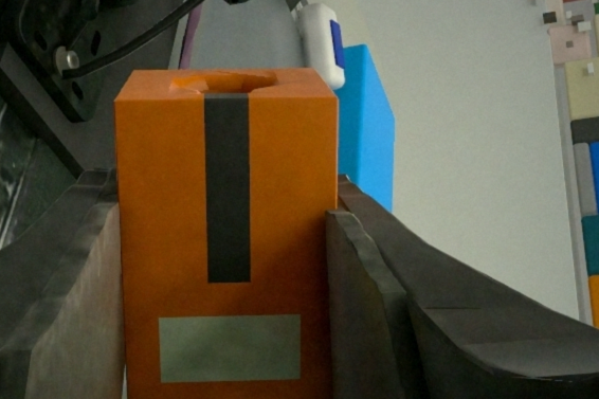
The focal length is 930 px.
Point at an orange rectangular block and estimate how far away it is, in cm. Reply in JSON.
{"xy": [237, 304], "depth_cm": 13.1}
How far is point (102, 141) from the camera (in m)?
0.485
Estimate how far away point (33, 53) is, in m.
0.421
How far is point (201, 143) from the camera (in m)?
0.125
